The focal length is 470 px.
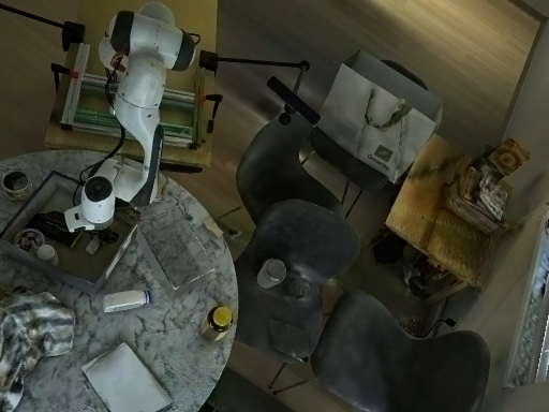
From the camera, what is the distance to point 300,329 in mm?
1878

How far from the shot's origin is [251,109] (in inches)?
118.01

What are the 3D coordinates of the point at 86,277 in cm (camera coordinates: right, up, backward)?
(-58.9, -22.3, -146.0)

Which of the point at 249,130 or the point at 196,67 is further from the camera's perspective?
the point at 249,130

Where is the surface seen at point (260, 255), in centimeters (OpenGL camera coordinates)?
(-6.3, -21.5, -201.5)

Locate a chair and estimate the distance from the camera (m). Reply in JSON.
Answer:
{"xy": [374, 341], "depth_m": 1.990}

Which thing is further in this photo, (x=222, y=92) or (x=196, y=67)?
(x=222, y=92)

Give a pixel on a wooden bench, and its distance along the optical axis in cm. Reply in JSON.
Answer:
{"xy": [439, 236], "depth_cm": 236.7}

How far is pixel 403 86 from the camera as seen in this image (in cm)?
227.9

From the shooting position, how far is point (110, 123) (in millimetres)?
1744

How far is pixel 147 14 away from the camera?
1230 mm

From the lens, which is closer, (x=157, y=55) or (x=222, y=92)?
(x=157, y=55)

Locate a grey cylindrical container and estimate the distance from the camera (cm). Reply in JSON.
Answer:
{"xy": [270, 268], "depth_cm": 197.3}

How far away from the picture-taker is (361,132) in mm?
2309

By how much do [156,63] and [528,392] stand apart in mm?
1575

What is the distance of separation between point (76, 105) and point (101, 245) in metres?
0.577

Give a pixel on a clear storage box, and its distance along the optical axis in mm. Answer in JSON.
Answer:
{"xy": [158, 239], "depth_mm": 1592}

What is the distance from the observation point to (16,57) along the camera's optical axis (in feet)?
8.672

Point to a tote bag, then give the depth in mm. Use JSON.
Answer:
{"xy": [392, 126], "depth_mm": 2229}

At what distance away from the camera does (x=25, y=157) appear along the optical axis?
158.8cm

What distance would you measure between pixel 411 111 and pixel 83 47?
1432mm

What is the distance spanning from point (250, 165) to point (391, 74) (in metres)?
0.851
